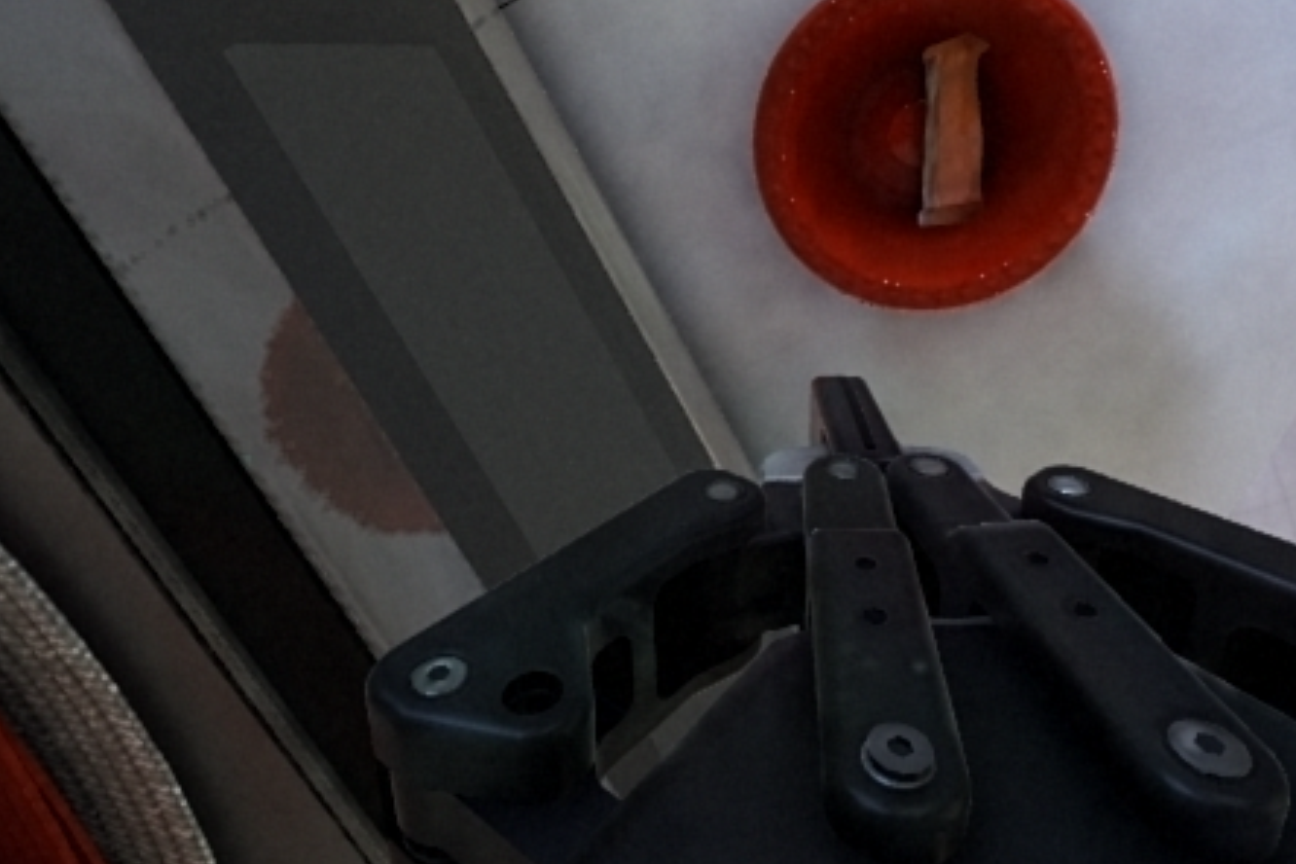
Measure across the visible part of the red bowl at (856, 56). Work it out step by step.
Physical size ≈ 14.9 cm
Opposite edges: (753, 132), (1117, 132)
Size in the image = 1117 - 753 = 364 px
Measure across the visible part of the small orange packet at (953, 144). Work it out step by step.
Physical size ≈ 8.3 cm
Opposite edges: (952, 224), (956, 38)
Size in the image = √((956 - 952)² + (224 - 38)²) = 186 px
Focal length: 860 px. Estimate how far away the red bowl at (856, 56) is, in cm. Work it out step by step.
Distance = focal length × physical size / size in the image = 860 × 14.9 / 364 = 35.2 cm
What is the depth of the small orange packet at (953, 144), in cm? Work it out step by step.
Distance = focal length × physical size / size in the image = 860 × 8.3 / 186 = 38.4 cm
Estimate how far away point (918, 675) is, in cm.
8.0
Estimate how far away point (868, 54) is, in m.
0.39
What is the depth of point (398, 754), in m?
0.08
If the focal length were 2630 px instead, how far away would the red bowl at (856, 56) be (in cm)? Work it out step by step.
Distance = focal length × physical size / size in the image = 2630 × 14.9 / 364 = 107.7 cm
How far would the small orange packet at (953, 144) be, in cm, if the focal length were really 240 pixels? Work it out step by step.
Distance = focal length × physical size / size in the image = 240 × 8.3 / 186 = 10.7 cm
